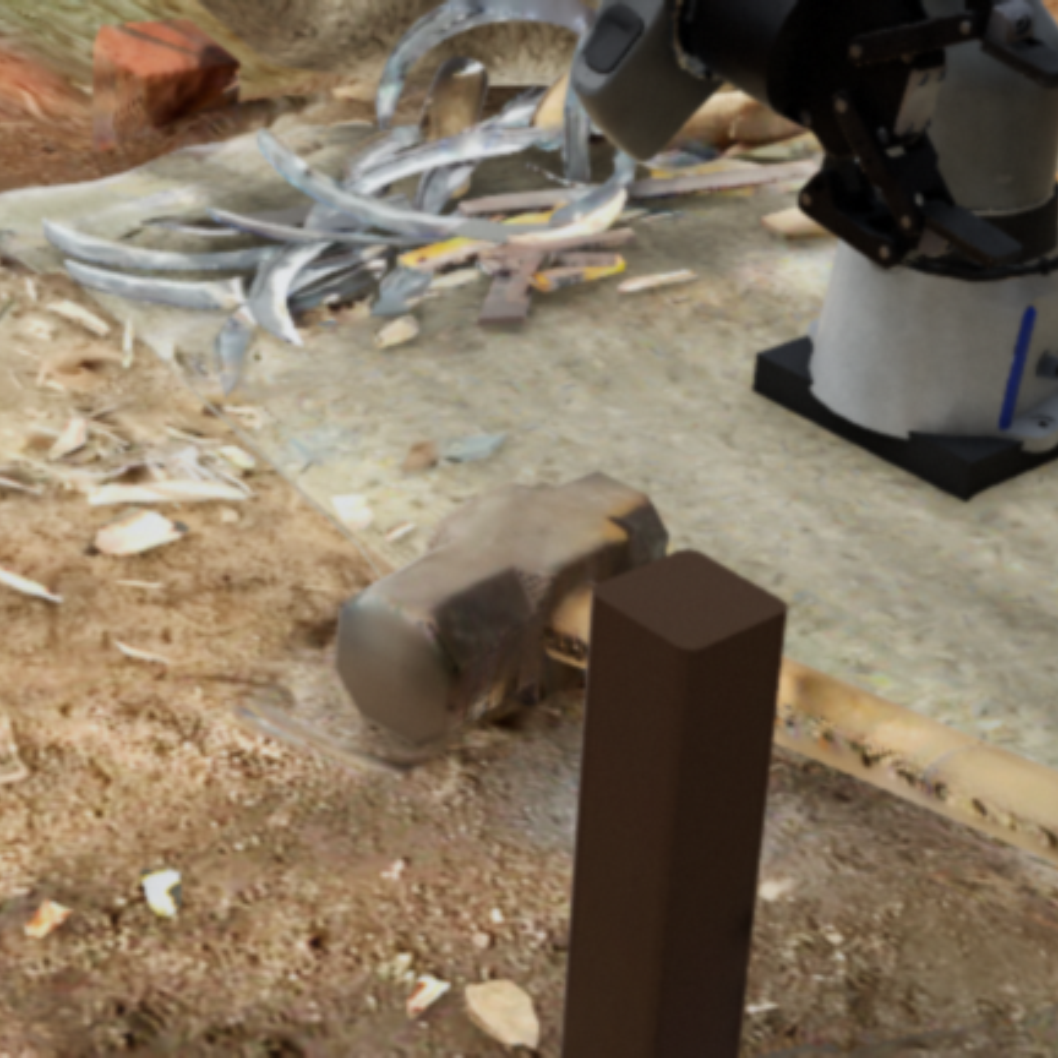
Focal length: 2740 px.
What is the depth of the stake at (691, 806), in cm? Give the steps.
Real size ≈ 4.5 cm
Endpoints: (578, 799), (766, 812)
Size in pixels = √((766 − 578)² + (812 − 799)²) = 188 px
Distance from the camera = focal length × real size / size in pixels = 2740 × 4.5 / 188 = 65.6 cm
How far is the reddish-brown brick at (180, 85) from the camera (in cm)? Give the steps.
Real size ≈ 11.0 cm
Endpoints: (93, 85), (240, 85)
Size in pixels = 240 − 93 = 147 px
Distance from the camera = focal length × real size / size in pixels = 2740 × 11.0 / 147 = 205.0 cm
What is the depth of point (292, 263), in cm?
175.0
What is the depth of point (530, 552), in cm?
133.3
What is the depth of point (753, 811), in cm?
65.6
